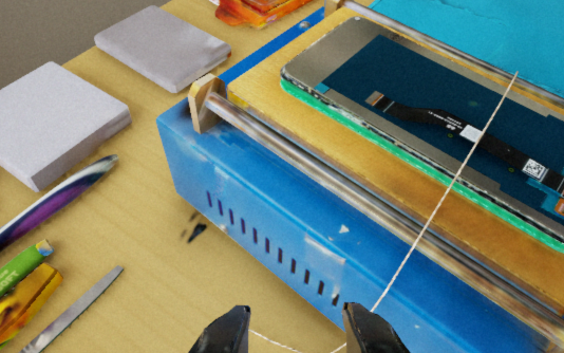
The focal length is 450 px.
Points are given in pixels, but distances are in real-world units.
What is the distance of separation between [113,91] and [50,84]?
1.97 inches

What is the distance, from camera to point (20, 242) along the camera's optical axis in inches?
12.06

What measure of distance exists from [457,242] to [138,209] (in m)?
0.222

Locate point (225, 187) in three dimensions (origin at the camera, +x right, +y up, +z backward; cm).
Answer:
(-3.2, -0.6, -25.6)

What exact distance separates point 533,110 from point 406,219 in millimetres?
98

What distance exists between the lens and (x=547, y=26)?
48.0 centimetres

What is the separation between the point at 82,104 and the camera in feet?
1.185

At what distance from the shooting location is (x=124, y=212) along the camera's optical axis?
32.3 cm

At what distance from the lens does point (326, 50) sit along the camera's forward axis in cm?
25.4

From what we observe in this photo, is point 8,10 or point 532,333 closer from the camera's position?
point 532,333

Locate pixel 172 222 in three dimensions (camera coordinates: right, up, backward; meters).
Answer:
(-0.077, -0.032, -0.319)

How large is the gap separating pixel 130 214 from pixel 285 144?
0.511ft

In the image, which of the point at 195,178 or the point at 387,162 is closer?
the point at 387,162

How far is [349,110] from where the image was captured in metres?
0.225

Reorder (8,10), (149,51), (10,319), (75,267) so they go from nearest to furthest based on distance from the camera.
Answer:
(10,319), (75,267), (149,51), (8,10)

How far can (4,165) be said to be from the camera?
33.3 cm

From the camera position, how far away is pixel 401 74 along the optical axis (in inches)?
9.55
